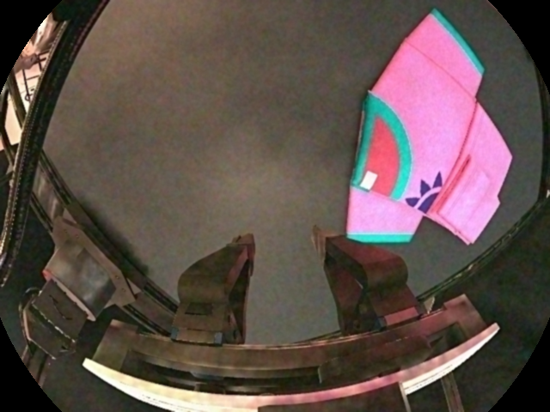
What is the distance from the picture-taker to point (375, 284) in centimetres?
6.7

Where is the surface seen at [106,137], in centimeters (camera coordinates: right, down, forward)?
(-21.3, -8.6, 18.6)

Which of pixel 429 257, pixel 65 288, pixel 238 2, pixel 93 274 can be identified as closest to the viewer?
pixel 238 2

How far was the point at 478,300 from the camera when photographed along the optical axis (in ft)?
0.719

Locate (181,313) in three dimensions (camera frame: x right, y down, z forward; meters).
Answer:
(-0.035, 0.040, 0.063)

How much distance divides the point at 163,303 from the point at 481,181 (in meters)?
0.543

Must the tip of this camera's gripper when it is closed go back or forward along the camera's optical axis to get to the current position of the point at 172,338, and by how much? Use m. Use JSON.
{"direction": "back", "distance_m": 0.095}

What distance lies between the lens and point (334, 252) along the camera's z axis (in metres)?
0.103

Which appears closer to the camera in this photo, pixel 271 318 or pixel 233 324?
pixel 233 324

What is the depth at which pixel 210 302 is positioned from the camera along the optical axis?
0.069 metres

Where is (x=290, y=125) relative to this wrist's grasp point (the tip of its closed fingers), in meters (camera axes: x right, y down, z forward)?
(0.009, -0.096, 0.033)

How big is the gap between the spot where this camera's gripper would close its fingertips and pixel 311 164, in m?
0.086

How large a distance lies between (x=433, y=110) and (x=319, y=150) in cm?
13.5

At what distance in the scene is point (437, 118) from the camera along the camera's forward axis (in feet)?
0.503

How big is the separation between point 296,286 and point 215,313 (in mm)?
244

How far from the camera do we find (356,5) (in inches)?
4.53

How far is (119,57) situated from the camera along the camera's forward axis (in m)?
0.139

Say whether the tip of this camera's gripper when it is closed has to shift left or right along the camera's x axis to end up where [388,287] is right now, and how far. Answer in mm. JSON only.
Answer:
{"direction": "right", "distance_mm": 40}

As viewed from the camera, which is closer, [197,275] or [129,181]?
[197,275]

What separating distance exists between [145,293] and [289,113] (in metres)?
0.385

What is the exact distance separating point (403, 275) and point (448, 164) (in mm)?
196

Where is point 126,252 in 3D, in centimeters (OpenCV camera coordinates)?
(-25.4, 8.0, 28.0)

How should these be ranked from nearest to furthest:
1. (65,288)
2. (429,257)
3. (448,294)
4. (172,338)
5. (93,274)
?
1. (172,338)
2. (65,288)
3. (93,274)
4. (429,257)
5. (448,294)

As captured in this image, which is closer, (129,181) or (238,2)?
(238,2)

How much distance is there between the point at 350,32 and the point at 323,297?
35.3cm

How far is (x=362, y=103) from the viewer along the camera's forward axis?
6.52 inches

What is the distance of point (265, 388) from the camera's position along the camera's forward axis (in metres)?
0.058
